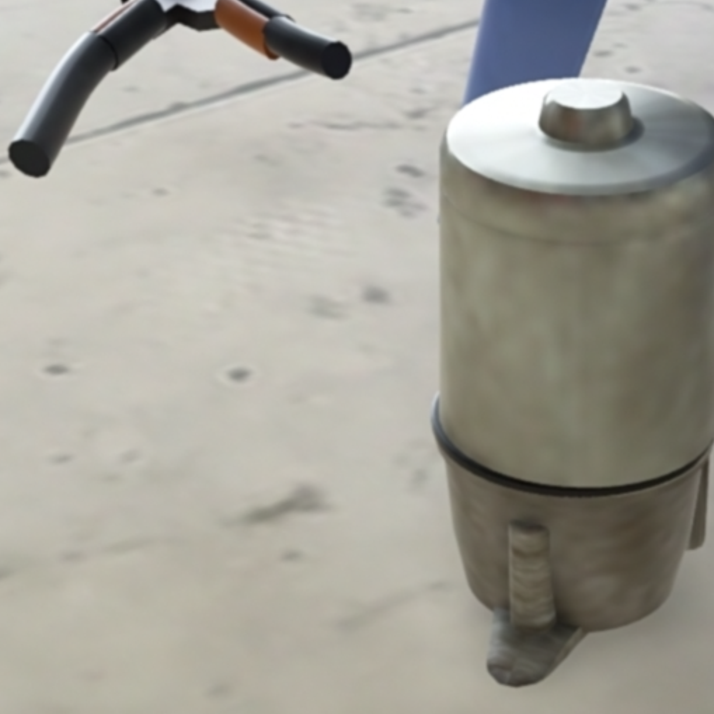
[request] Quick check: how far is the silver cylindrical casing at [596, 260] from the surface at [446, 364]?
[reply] I get 49 mm.
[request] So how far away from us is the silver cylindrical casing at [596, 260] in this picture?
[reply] Maybe 491 mm.
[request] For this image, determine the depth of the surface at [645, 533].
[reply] Maybe 529 mm.
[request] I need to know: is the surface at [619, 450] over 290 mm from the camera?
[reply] yes
